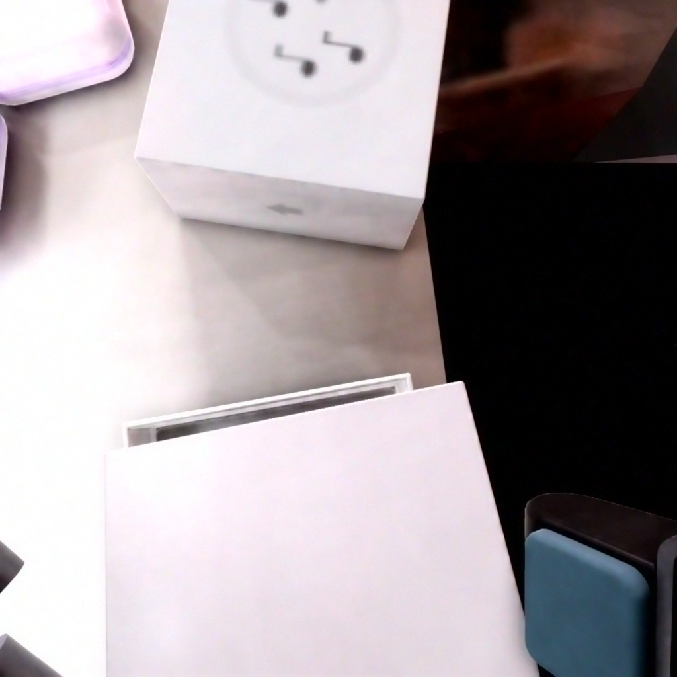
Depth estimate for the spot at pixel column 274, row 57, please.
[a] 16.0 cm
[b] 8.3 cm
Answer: [a]
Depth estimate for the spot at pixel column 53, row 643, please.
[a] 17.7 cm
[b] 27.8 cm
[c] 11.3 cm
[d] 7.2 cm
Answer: [a]
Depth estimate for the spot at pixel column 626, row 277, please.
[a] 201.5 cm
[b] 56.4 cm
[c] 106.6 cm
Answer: [b]
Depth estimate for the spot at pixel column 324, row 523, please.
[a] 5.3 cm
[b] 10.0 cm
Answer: [b]
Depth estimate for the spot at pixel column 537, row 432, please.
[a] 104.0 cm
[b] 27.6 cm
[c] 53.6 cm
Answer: [c]
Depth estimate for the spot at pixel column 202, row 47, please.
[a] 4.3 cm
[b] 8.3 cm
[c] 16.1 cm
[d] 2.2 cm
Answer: [c]
